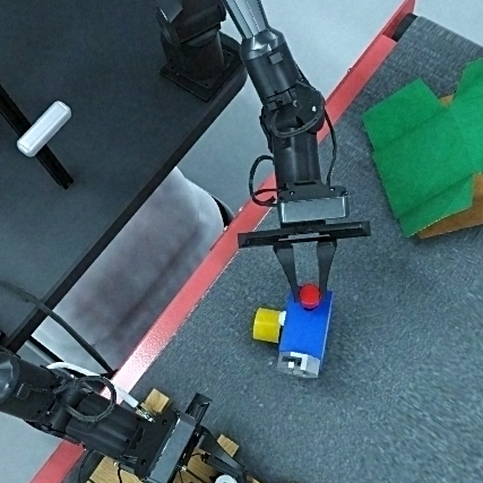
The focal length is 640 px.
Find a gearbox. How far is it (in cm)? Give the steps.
Location: (299, 324)
Edges: (283, 328), (326, 335)
Apparent size = sqrt((326 - 283)^2 + (335 - 328)^2) = 44 px
Physical size: about 5.6 cm
Distance = focal length * physical size / apparent size = 640 * 5.6 / 44 = 81.5 cm
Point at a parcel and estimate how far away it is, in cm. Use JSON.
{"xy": [476, 164], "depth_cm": 89.5}
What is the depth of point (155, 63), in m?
1.126
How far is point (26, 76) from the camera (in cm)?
112.9
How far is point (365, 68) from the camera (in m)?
1.074
